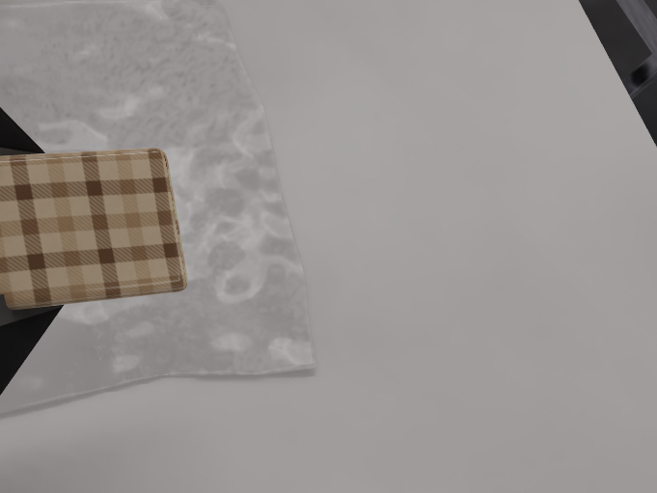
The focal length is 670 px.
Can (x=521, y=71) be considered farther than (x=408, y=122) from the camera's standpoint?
Yes

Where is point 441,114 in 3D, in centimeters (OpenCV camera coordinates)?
(8.1, -9.4, 47.5)

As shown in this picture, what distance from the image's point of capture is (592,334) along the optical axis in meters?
0.44

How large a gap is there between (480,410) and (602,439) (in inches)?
3.32

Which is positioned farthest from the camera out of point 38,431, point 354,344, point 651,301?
point 651,301

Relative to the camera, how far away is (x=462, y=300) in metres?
0.43

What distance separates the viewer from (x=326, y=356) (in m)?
0.39

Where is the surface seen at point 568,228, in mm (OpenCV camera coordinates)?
(170, -13, 469)

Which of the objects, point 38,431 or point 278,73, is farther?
point 278,73

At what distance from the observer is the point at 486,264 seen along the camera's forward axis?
1.447ft

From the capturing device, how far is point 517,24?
0.53 m

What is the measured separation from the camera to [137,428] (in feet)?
1.15

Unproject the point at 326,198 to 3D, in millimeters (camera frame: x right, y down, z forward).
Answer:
(-1, -31, 428)

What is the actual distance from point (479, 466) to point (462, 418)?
29mm

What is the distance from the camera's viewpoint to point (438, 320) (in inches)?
16.44

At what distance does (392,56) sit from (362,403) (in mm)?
250

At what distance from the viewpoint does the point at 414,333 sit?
41.0 cm

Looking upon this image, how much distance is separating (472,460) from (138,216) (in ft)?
1.01

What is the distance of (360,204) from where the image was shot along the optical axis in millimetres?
433

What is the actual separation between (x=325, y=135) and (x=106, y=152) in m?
0.31

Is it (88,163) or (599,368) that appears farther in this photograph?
(599,368)

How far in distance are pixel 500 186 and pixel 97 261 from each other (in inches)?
14.60

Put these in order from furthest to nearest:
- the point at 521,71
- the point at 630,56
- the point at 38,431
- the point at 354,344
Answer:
1. the point at 630,56
2. the point at 521,71
3. the point at 354,344
4. the point at 38,431
